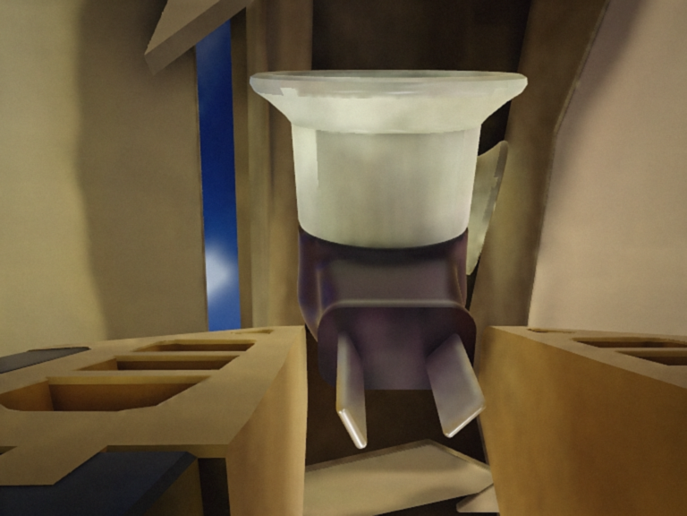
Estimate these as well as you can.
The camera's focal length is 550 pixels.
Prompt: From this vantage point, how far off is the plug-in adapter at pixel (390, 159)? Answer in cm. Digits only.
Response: 9

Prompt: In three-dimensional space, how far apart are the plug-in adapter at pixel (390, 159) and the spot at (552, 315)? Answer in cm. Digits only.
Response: 6

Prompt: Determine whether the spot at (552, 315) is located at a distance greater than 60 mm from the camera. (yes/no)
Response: yes

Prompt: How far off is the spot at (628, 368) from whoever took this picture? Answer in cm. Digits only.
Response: 4

